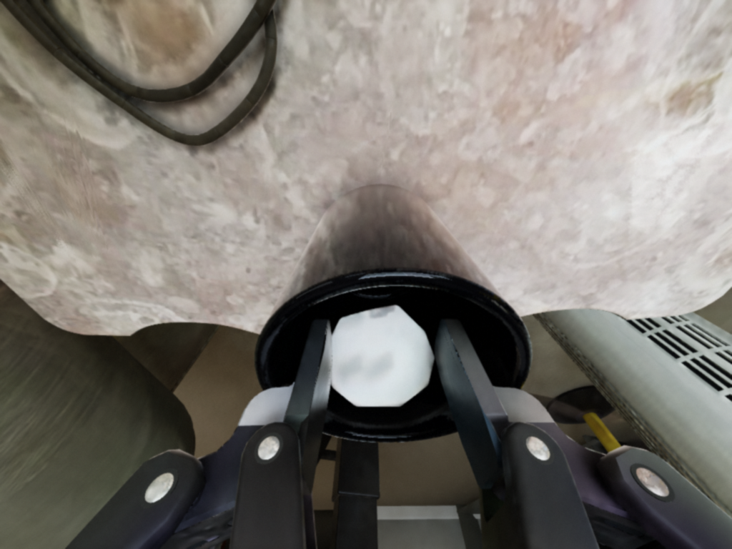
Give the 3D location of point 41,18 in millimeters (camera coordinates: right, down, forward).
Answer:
(-130, -103, 93)

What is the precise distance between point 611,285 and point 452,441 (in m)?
1.79

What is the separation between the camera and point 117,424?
251mm

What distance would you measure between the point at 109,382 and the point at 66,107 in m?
0.28

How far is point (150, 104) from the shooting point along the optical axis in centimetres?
11.2

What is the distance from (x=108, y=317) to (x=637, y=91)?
36.5cm

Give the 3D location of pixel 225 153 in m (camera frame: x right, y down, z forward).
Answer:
(-0.074, -0.064, 0.123)

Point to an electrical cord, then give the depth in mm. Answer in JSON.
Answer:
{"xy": [209, 78], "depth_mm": 101}

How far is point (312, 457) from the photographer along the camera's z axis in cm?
6.2

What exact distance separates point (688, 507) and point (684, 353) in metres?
0.42

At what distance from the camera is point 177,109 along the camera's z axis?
113mm

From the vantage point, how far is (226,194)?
134 mm

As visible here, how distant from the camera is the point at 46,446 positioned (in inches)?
7.81

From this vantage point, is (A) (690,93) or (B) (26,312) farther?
(B) (26,312)

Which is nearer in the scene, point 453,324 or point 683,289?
point 453,324

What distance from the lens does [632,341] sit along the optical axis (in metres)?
0.33

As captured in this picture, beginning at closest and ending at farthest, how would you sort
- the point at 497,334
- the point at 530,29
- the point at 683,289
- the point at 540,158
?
the point at 497,334 → the point at 530,29 → the point at 540,158 → the point at 683,289

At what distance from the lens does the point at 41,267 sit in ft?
0.53
